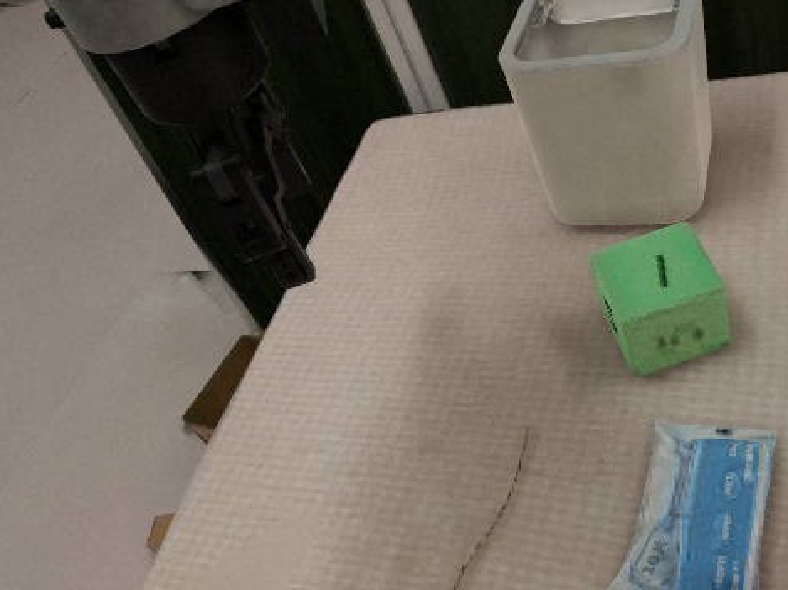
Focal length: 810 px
**the green cube at column 651, row 298, width**
8.8 cm

**Nearer to camera: the green cube at column 651, row 298, or the white trash bin at column 612, row 47?**
The green cube

